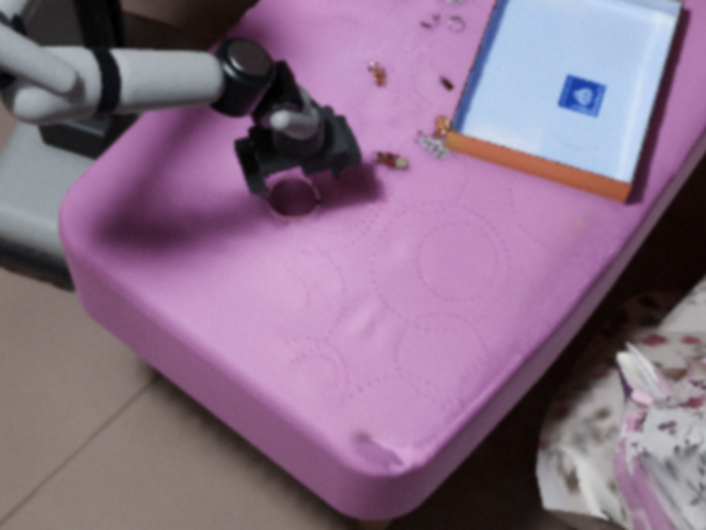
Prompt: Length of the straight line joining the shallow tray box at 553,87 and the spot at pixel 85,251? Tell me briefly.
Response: 0.64 metres or so.

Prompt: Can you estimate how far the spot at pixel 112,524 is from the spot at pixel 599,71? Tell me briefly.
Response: Straight line: 1.00 metres.

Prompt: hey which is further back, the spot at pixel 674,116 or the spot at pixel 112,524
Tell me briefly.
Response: The farther one is the spot at pixel 112,524.

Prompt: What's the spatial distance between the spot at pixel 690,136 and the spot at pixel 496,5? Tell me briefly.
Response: That's roughly 0.30 metres.

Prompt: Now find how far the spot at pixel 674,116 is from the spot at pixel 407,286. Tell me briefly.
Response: 0.43 metres

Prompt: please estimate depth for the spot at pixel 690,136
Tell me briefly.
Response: It's roughly 1.60 metres from the lens.

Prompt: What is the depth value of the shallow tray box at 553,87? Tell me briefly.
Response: Roughly 1.61 metres.

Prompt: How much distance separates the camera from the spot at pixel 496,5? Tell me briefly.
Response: 1.64 metres from the camera.

